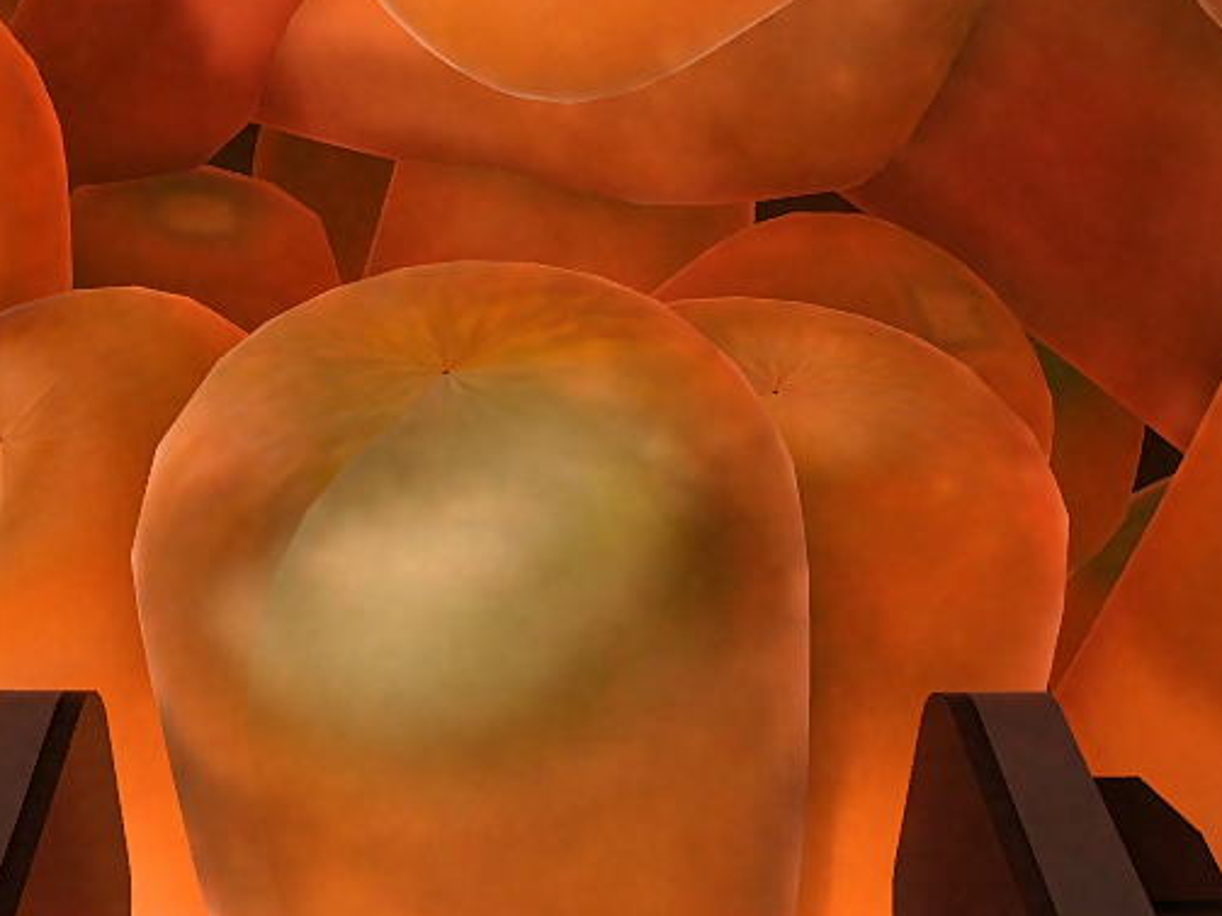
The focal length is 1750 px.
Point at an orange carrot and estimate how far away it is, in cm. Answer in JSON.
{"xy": [547, 562], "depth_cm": 8.7}
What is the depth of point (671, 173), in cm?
16.4
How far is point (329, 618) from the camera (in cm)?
8.8
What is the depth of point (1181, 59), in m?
0.151
